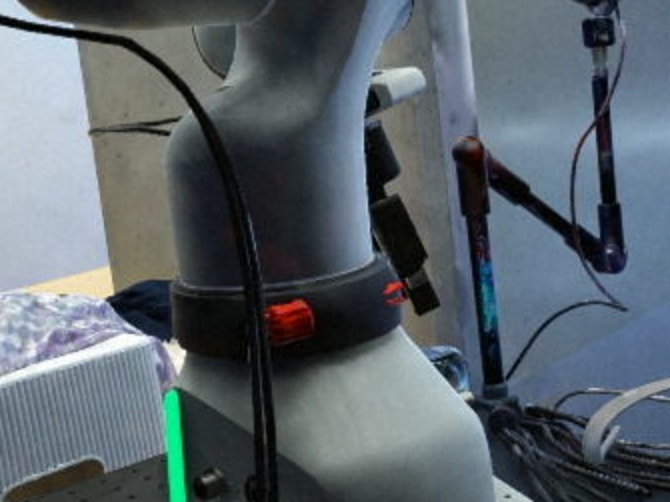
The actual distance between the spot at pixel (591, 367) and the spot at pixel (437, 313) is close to 1.2 feet.
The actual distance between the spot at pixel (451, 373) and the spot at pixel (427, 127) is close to 1.7 feet.
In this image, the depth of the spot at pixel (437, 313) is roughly 4.7 feet.
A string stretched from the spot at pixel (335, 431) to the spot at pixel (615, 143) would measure 4.1 feet.
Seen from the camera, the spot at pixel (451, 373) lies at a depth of 3.1 feet.
